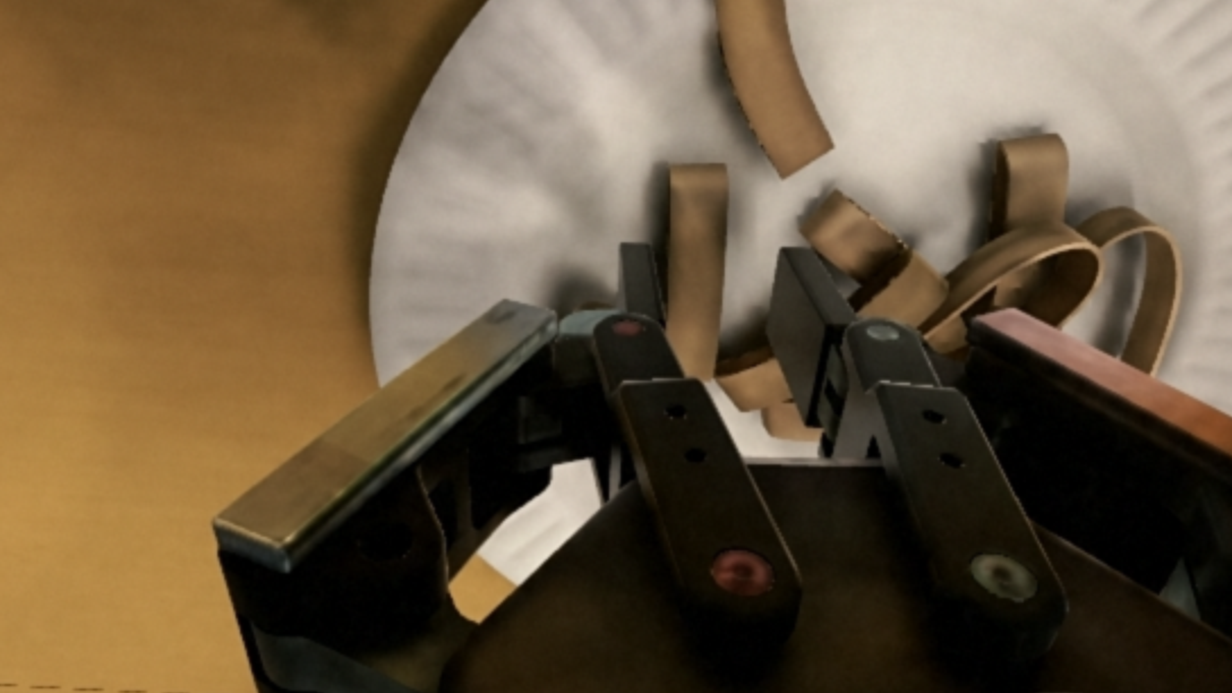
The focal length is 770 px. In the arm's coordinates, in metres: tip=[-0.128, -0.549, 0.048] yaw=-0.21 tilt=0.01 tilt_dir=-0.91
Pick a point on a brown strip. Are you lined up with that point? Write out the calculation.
Brown strip: pixel (764, 100)
Spot straight below the gripper: (705, 269)
Gap right in the image ≈ 0.009 m
Gap up in the image ≈ 0.038 m
Image right, in the arm's axes = (cos(yaw), sin(yaw)) = (cos(-0.21), sin(-0.21)) = (0.978, -0.208)
Image up, in the arm's axes = (-sin(yaw), cos(yaw)) = (0.208, 0.978)
Move = gap right · image right + gap up · image up = 0.009 · (0.978, -0.208) + 0.038 · (0.208, 0.978) = (0.017, 0.035) m
Goal = tip + move = (-0.128, -0.549) + (0.017, 0.035) = (-0.111, -0.514) m
Distance to move = √(0.017² + 0.035²) = 0.039 m
Lined up (within 0.02 m)? 0.039 ≥ 0.02, so no
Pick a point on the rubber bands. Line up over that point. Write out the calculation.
Rubber bands: pixel (1153, 340)
Spot straight below the gripper: (705, 269)
Gap right in the image ≈ 0.111 m
Gap up in the image ≈ -0.016 m
Image right, in the arm's axes = (cos(yaw), sin(yaw)) = (cos(-0.21), sin(-0.21)) = (0.978, -0.208)
Image up, in the arm's axes = (-sin(yaw), cos(yaw)) = (0.208, 0.978)
Move = gap right · image right + gap up · image up = 0.111 · (0.978, -0.208) + (-0.016) · (0.208, 0.978) = (0.105, -0.039) m
Goal = tip + move = (-0.128, -0.549) + (0.105, -0.039) = (-0.023, -0.588) m
Distance to move = √(0.105² + (-0.039)²) = 0.112 m
Lined up already (within 0.02 m)? 0.112 ≥ 0.02, so no
